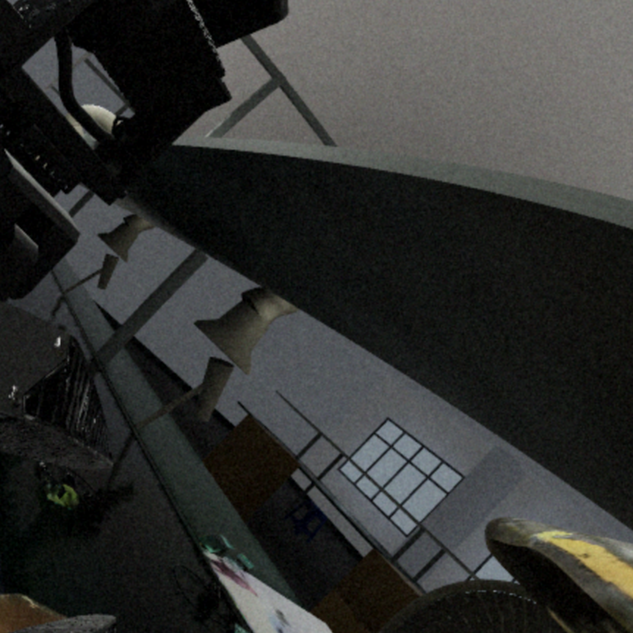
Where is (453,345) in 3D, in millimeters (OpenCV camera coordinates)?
(153, 30, 724)

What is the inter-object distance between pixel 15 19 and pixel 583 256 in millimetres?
316

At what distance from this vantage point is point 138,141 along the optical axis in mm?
329

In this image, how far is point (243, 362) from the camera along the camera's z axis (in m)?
1.46

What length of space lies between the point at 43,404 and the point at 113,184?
0.19 metres

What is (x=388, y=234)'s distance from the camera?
24.06 inches

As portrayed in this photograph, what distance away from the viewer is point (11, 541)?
52.8cm

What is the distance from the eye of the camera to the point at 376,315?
90.0 centimetres

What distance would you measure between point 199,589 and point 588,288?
69.2cm

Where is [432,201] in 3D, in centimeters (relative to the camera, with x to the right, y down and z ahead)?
(8.5, -8.7, 48.0)

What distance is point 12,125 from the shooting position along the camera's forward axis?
11.44 inches

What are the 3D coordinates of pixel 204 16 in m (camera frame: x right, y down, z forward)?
(-0.056, -0.164, 0.326)

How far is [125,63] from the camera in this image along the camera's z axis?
283 mm

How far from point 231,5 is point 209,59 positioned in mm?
60

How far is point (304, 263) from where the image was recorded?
99.9cm

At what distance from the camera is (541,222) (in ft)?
1.24
